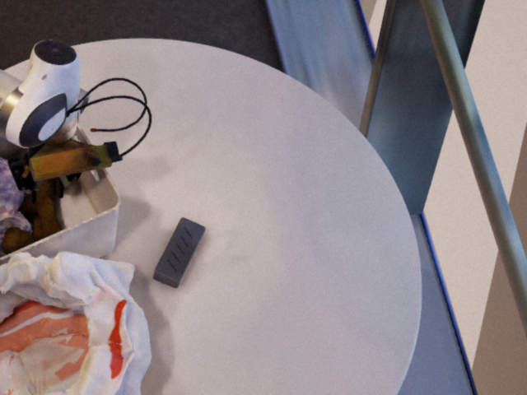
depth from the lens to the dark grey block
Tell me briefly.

Maybe 10.4ft.

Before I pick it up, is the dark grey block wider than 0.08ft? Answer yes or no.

Yes

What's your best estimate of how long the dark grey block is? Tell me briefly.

0.4ft or so.

